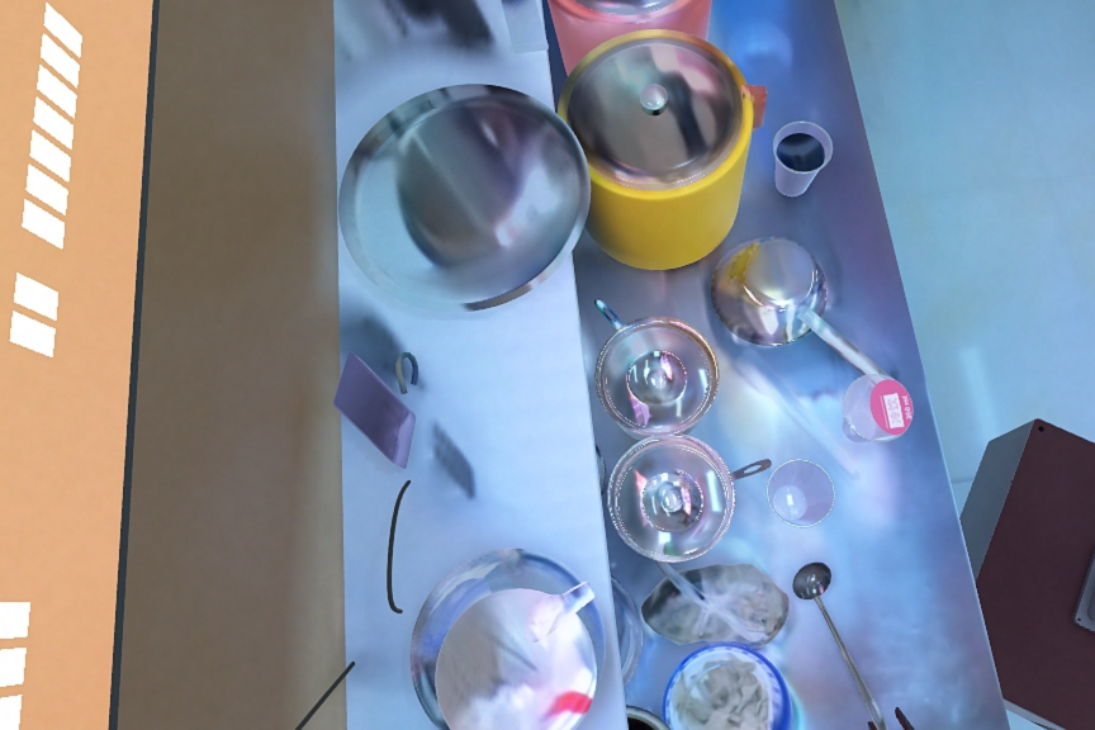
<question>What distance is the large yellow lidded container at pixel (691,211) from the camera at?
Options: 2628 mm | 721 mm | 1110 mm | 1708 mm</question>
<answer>1110 mm</answer>
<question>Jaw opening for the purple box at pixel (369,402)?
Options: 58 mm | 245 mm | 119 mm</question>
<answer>58 mm</answer>
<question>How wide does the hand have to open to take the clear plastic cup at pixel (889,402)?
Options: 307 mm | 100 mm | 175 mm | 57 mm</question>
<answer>100 mm</answer>
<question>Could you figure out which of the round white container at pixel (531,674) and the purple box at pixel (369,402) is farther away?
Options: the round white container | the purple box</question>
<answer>the purple box</answer>
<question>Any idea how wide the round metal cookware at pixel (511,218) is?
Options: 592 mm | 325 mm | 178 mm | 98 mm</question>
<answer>325 mm</answer>
